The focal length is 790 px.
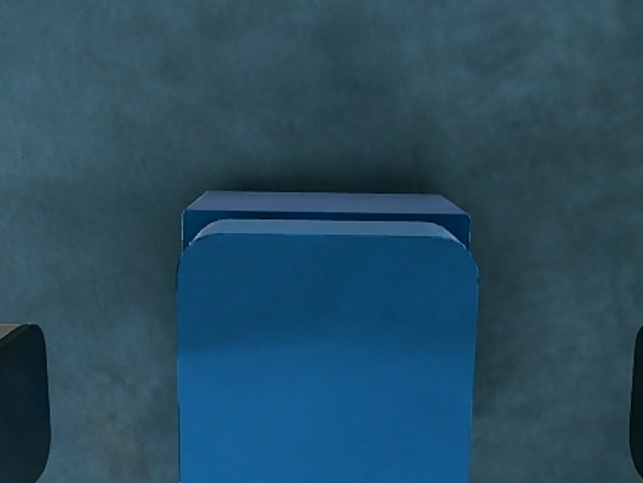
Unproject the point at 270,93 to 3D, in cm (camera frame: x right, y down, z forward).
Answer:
(-1.3, -3.8, 20.2)

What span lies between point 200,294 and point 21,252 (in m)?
0.08

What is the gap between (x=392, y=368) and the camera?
0.15 metres

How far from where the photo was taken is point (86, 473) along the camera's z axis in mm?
219

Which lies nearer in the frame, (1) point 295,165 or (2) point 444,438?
(2) point 444,438

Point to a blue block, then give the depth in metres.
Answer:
(365, 286), 0.153 metres

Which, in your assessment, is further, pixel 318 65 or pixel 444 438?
pixel 318 65

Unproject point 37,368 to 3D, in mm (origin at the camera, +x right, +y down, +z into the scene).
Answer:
(-40, 18, 111)

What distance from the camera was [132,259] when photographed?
0.685 feet

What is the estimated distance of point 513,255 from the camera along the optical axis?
210 mm

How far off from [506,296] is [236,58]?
0.310ft

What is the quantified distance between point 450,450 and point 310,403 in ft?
0.10

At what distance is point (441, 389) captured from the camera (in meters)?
0.16

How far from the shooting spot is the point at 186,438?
157mm

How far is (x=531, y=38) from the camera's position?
0.658ft

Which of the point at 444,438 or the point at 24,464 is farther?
the point at 444,438

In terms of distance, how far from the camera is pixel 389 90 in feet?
0.66

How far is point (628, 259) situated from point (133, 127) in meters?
0.14
